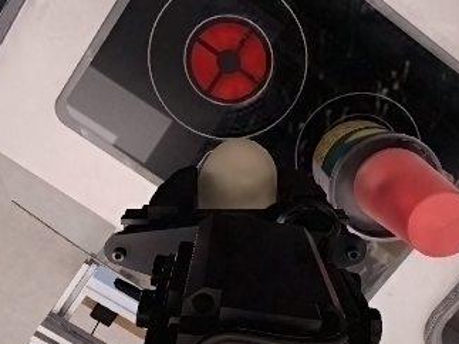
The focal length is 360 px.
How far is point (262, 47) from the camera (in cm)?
24.6
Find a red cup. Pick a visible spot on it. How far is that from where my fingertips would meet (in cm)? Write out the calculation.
Where the fingertips would meet: at (236, 189), depth ≈ 20.5 cm
Red cup: at (442, 228), depth ≈ 15.6 cm
Ahead = object depth - fingertip depth = 15.6 - 20.5 = -4.9 cm
Right of the fingertips ≈ 8.9 cm
Down from the fingertips ≈ 1.0 cm
Straight-line distance = √(ahead² + right² + down²) = √((-4.9)² + 8.9² + 1.0²) = 10.2 cm
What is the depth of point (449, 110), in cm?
25.5
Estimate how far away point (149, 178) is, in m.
0.264
